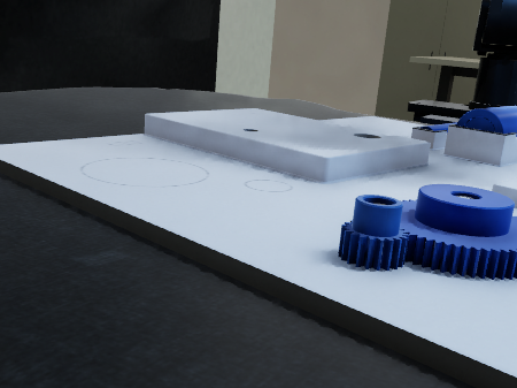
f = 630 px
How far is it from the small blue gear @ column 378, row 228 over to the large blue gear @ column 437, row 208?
2.9 centimetres
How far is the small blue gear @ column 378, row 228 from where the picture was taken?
20.2 centimetres
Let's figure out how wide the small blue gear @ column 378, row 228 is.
2.2 centimetres
